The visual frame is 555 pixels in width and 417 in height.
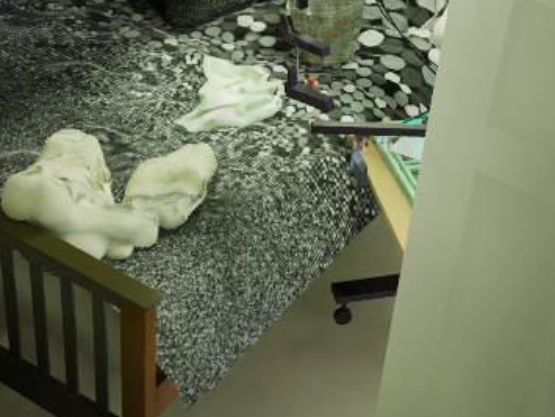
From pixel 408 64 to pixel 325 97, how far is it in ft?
3.560

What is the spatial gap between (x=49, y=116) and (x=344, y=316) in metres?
1.178

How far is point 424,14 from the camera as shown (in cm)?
395.9

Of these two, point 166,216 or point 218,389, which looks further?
point 218,389

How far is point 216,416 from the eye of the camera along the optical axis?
3.503 metres

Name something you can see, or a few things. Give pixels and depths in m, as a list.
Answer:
- white towel (235,94): 3.344 m

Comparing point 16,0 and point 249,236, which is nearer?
point 249,236

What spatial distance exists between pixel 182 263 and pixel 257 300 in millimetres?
239

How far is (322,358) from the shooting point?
12.199ft

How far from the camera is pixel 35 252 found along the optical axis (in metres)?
2.718

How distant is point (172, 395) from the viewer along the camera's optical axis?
116.52 inches

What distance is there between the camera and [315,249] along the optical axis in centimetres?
320.1

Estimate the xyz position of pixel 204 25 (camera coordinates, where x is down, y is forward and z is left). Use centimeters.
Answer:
(-61.4, 380.6, 24.7)

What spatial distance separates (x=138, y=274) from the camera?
2.842 m

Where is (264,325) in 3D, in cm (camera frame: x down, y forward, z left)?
(30.7, 300.9, 3.3)

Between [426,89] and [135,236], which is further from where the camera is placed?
[426,89]

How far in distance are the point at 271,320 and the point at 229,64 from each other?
89.4 cm

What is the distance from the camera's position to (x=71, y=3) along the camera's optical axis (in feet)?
12.616
